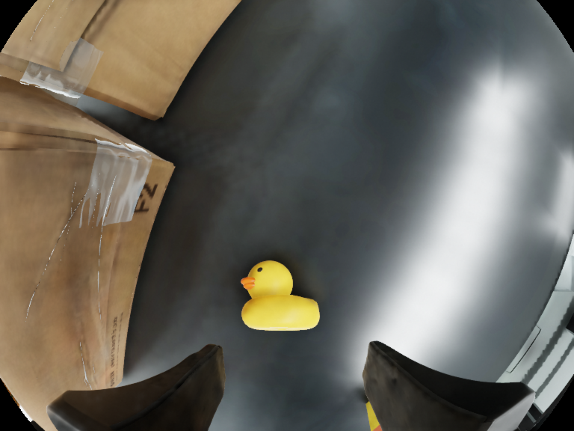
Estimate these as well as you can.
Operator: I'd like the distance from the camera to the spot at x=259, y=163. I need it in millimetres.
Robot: Close to 146 mm.
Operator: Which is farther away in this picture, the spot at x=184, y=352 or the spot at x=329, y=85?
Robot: The spot at x=184, y=352 sits farther back.
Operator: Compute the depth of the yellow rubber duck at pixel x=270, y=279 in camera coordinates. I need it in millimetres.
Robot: Roughly 124 mm from the viewpoint.
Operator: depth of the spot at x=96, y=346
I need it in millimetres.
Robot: Its depth is about 122 mm.
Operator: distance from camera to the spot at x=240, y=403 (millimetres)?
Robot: 165 mm or so.
